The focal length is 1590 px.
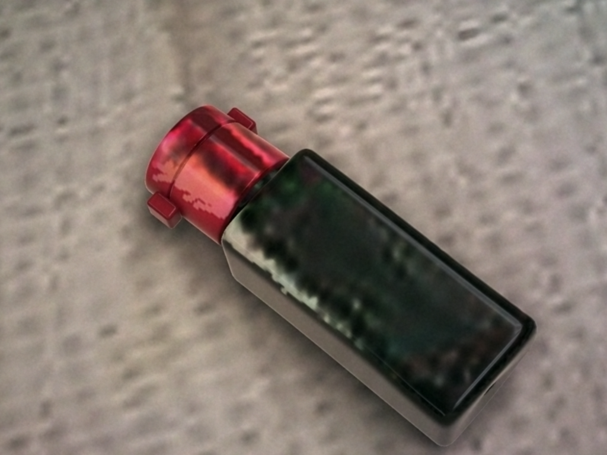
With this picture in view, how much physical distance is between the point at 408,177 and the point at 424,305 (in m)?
0.060

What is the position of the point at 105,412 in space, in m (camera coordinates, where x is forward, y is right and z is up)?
(0.421, -0.052, -0.049)

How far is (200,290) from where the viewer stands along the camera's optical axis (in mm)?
431

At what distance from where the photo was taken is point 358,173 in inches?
17.33

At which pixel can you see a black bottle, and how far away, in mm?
(432,350), 385 mm

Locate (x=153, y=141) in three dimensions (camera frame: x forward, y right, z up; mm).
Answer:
(445, -42, 24)

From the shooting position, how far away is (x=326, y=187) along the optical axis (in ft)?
1.318

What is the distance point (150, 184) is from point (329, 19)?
0.078m

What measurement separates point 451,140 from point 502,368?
8.2 cm

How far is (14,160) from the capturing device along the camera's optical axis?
1.469ft

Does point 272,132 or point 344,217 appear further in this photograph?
point 272,132

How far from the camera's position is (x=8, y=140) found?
45.0 centimetres

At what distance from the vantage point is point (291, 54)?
455 mm

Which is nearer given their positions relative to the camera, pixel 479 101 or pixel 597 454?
pixel 597 454

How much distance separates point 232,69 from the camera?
0.454m

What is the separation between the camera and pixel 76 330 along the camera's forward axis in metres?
0.429

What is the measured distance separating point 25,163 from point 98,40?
0.043 m
